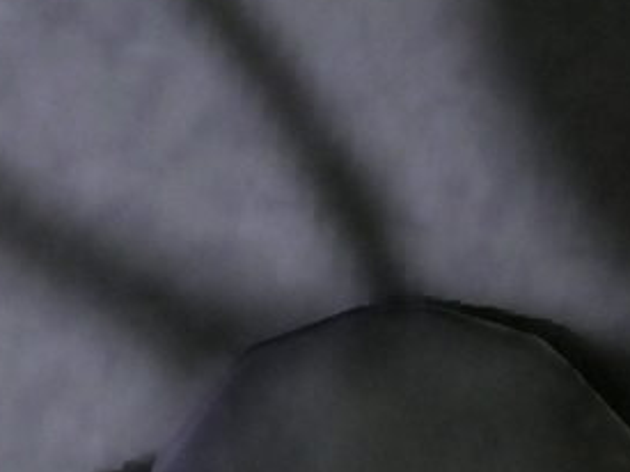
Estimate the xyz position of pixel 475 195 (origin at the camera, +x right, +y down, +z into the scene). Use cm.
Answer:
(2.0, -0.5, 16.3)

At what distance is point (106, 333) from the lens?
0.160 meters

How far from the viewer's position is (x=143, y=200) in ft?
0.521

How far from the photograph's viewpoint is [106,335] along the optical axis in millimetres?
160

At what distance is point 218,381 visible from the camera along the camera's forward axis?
0.531 ft

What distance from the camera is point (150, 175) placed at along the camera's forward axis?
0.159m

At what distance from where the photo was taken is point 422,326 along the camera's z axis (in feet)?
0.513

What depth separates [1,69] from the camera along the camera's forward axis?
0.156 meters

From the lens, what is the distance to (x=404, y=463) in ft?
0.465

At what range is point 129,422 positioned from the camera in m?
0.162

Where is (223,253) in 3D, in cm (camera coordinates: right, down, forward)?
(-1.2, 0.2, 16.1)

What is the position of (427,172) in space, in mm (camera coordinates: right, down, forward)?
(14, -8, 162)
